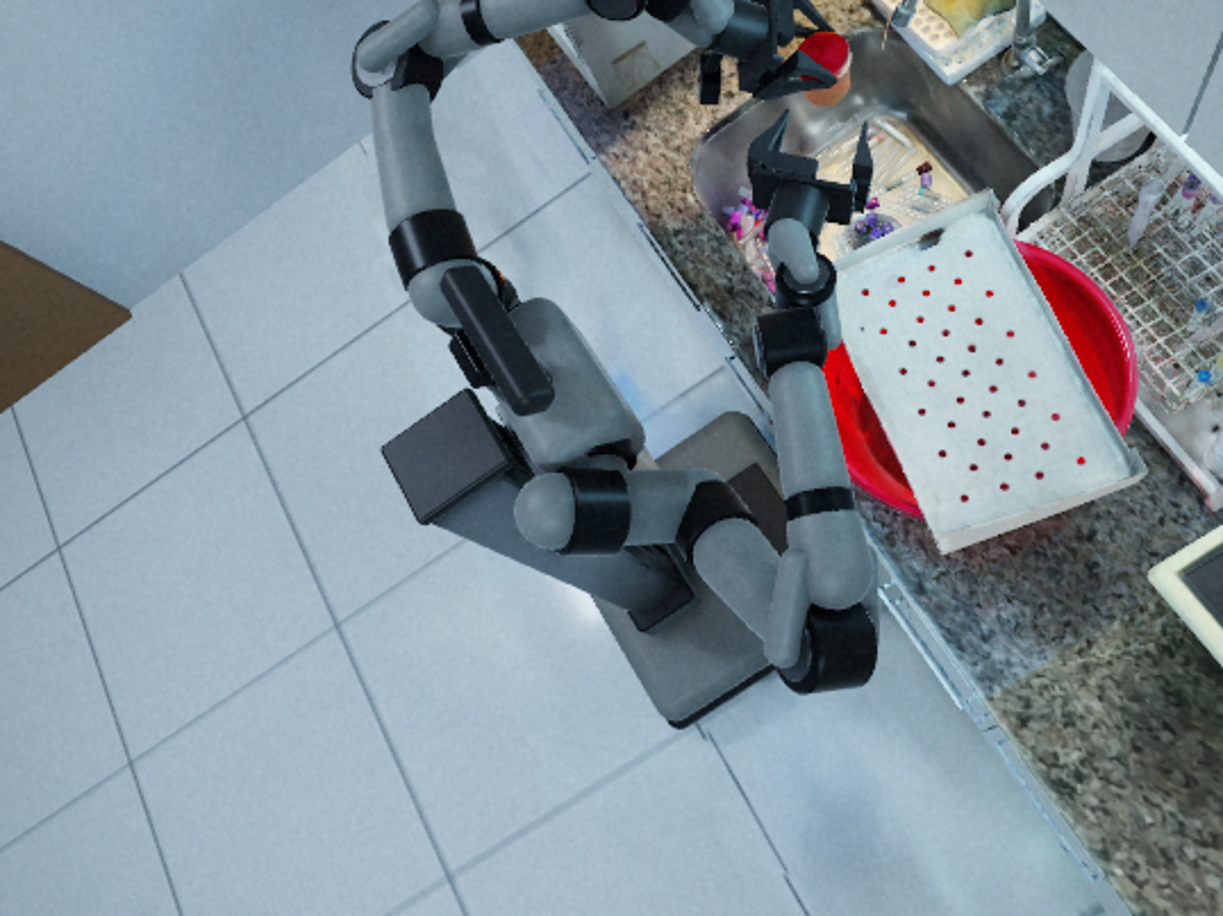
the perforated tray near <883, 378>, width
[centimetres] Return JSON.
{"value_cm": 21.4}
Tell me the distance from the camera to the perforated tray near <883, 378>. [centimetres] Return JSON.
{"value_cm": 119.4}
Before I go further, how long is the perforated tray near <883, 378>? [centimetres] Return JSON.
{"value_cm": 36.5}
